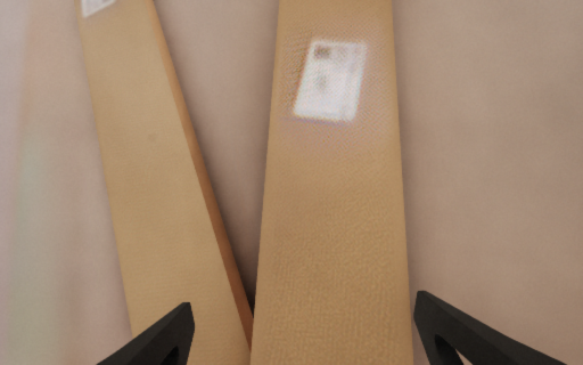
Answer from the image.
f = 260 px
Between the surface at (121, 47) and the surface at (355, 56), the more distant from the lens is the surface at (121, 47).
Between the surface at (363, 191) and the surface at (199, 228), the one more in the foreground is the surface at (363, 191).
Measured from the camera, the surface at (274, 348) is 0.137 m away.
